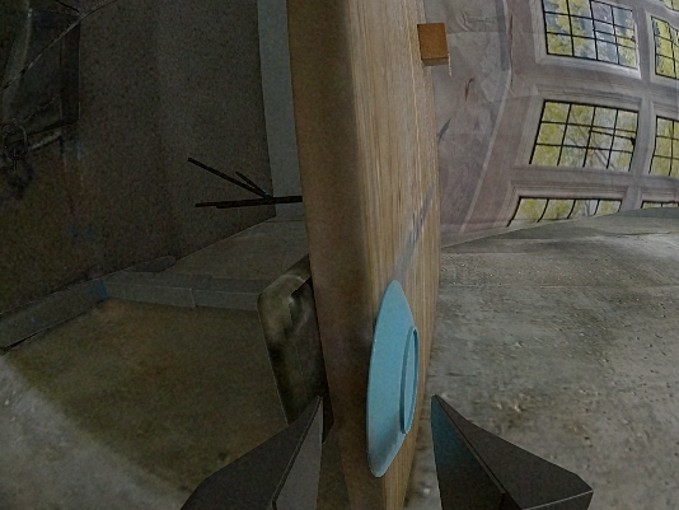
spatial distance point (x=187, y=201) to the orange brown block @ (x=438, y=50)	103.0 cm.
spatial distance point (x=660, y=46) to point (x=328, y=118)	104.2 cm.
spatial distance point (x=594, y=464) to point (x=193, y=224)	129.2 cm.
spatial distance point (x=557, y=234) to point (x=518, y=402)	91.1 cm.
